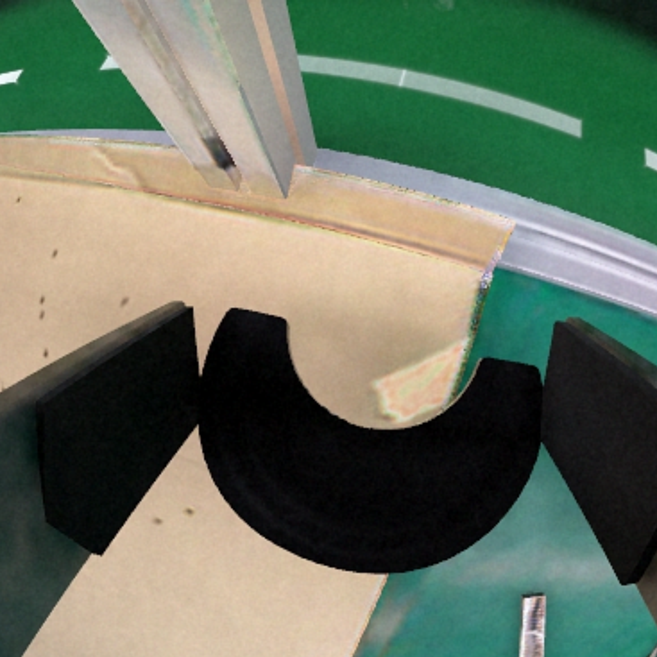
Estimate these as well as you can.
**Determine the vertical component, in the gripper camera image, of the pliers's offset from the gripper's pointing line.
(A) up: 7.8 in
(B) down: 7.8 in**
(B) down: 7.8 in

**Determine the vertical component, in the gripper camera image, of the thin white strip's offset from the gripper's pointing line.
(A) down: 6.5 in
(B) up: 6.5 in**
(A) down: 6.5 in

**is the pliers on the gripper's right side
(A) No
(B) Yes**
(B) Yes

**What forward advance puts the fingertips level with the pliers?
(A) 0.6 in
(B) 1.3 in**
(A) 0.6 in

